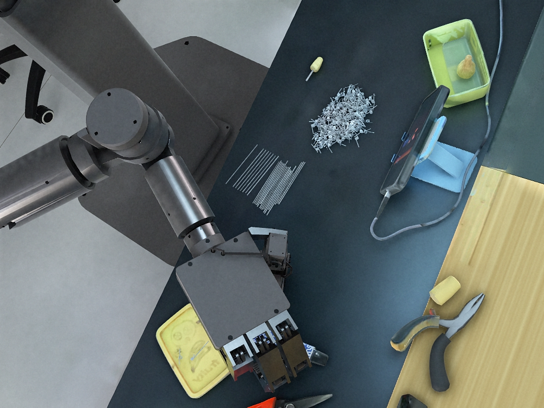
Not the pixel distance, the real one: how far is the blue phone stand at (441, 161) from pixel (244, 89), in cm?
74.1
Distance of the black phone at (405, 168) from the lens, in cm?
74.2
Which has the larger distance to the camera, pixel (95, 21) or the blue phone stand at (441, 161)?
pixel (95, 21)
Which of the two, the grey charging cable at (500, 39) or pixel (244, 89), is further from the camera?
pixel (244, 89)
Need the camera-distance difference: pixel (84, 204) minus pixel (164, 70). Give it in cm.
32.2
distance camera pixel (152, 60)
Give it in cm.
109.1
